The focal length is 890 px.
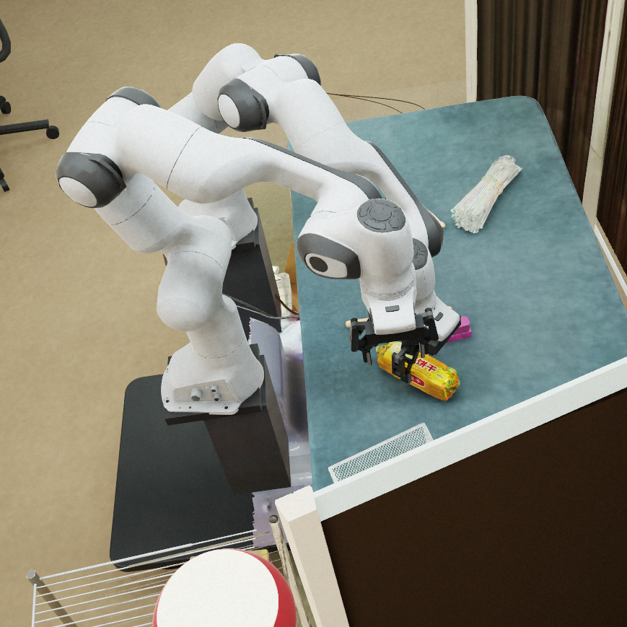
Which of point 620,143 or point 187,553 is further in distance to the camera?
point 620,143

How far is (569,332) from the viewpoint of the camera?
1.910 metres

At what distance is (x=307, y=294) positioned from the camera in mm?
2093

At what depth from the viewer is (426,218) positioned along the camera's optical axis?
1702 millimetres

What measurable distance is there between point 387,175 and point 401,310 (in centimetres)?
41.9

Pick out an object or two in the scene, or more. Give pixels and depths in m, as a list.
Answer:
- white mesh wedge (426, 433): 1.673 m

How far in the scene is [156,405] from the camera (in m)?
2.648

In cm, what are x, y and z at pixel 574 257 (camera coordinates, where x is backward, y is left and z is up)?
(-205.0, -60.1, 12.8)

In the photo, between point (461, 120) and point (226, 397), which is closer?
point (226, 397)

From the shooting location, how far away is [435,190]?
2.274m

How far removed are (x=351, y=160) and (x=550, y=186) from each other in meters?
0.765

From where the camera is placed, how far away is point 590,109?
2570mm

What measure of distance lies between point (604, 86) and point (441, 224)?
723mm

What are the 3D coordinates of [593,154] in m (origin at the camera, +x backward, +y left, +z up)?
(-2.665, -0.839, 0.478)

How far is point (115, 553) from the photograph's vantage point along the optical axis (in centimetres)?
234.3

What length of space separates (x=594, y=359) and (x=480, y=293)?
300 millimetres

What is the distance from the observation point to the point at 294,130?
1653mm

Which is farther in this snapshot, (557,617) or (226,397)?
(226,397)
